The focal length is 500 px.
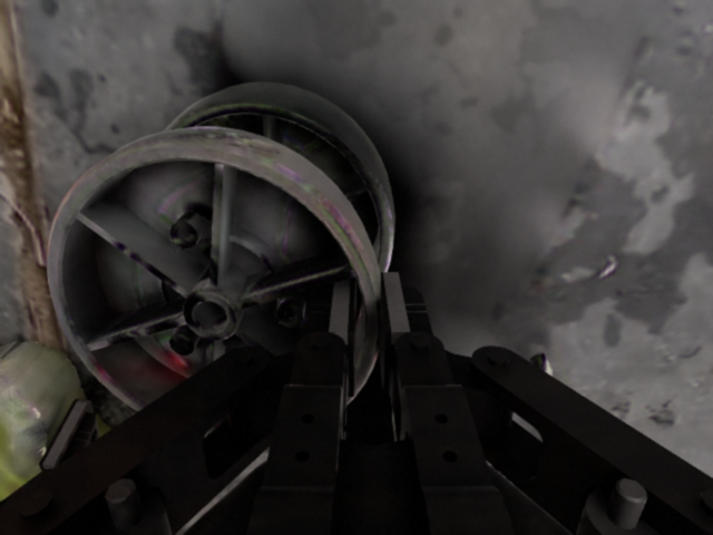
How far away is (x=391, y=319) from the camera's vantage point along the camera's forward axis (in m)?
0.14

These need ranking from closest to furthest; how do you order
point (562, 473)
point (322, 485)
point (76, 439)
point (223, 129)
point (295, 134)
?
1. point (322, 485)
2. point (562, 473)
3. point (223, 129)
4. point (295, 134)
5. point (76, 439)

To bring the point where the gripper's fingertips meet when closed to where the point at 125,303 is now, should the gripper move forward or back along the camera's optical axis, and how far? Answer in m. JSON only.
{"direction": "forward", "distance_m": 0.022}

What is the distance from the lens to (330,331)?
130 millimetres

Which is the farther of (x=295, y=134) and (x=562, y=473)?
(x=295, y=134)

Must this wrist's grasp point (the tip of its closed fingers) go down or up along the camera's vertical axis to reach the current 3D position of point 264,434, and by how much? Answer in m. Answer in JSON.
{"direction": "down", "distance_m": 0.028}

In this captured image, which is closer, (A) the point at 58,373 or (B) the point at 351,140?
(B) the point at 351,140

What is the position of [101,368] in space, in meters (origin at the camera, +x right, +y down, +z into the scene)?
(-0.088, 0.035, 0.171)

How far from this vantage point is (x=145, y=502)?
0.09m

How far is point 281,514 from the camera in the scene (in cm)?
7.4

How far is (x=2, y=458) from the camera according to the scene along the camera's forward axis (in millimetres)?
241

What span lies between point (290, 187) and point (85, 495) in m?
0.08

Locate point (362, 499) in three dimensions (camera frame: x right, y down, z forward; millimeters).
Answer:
(1, 40, 85)

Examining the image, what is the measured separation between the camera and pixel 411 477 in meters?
0.09

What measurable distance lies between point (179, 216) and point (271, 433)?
8.1cm

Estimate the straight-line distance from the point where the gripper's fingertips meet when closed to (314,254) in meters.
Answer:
0.03

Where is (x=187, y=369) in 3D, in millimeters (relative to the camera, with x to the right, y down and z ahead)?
(-66, 40, 194)

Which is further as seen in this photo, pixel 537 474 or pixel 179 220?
pixel 179 220

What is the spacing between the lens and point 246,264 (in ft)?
0.56

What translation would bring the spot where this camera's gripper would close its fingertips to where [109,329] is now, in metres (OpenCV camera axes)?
(-0.090, 0.009, 0.012)

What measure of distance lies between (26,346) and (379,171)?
0.21 metres

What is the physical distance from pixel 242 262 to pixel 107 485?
92 millimetres

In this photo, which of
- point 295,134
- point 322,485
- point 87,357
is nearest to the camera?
point 322,485

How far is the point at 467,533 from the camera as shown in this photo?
71mm

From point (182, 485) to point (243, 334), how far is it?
0.203ft

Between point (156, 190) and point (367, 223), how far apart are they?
3.74 inches

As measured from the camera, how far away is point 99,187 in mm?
142
